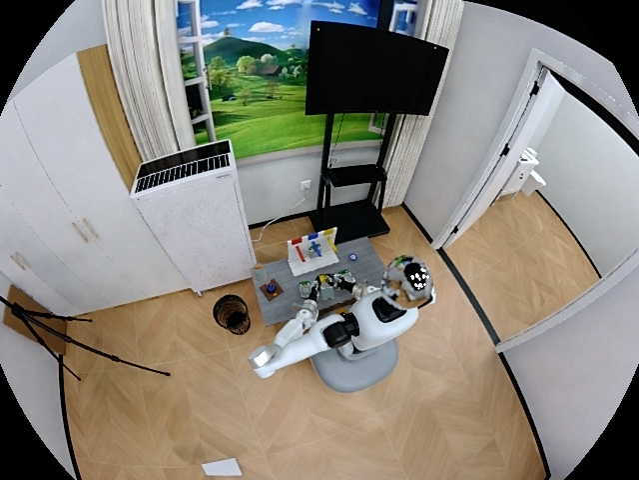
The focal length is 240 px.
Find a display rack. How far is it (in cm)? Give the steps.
Pixel: (300, 247)
Edge pixels: (288, 259), (335, 246)
Apparent size = √((335 - 288)² + (259 - 246)²) = 49 px
True size ≈ 33.9 cm
Distance = focal length · true size / apparent size = 240 · 33.9 / 49 = 166.0 cm
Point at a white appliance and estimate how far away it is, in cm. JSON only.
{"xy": [203, 233], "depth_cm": 124.1}
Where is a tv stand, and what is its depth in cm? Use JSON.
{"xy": [385, 64], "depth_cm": 108.5}
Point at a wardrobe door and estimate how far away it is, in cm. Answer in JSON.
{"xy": [87, 300], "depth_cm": 123.9}
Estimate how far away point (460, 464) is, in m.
0.954
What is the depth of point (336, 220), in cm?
219.1
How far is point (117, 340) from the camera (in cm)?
132.5
